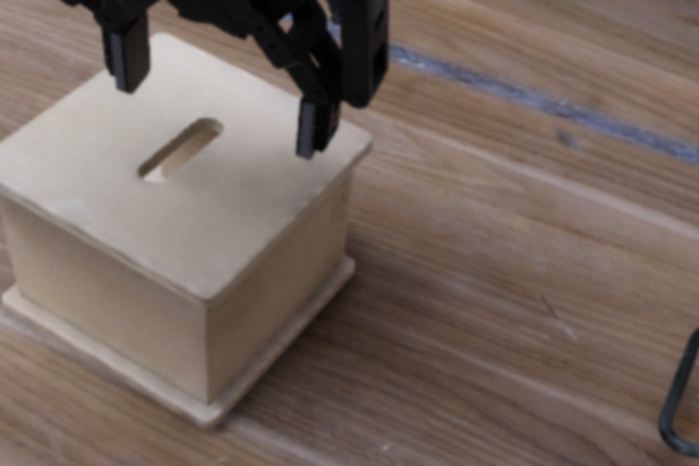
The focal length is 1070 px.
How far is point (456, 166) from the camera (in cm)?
74.8
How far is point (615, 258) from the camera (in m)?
0.707
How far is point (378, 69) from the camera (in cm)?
46.2
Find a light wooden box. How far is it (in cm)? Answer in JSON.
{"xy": [207, 276], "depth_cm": 50.6}
